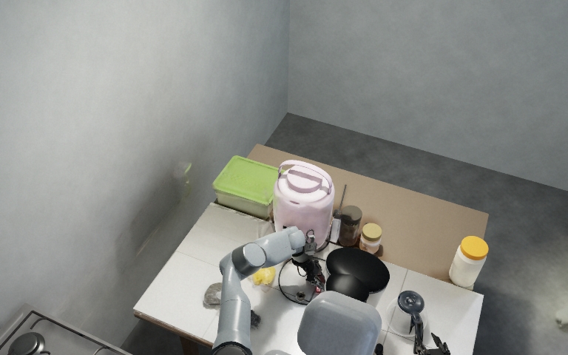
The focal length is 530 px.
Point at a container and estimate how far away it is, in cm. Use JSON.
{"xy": [248, 208], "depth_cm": 233.6}
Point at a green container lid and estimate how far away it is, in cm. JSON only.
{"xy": [237, 174], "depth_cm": 239.1}
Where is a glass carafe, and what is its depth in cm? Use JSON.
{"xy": [414, 316], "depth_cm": 185.5}
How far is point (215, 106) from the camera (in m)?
3.003
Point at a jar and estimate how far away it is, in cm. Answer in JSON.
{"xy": [462, 265], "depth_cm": 203.0}
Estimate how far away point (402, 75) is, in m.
3.610
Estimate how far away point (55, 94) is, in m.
1.819
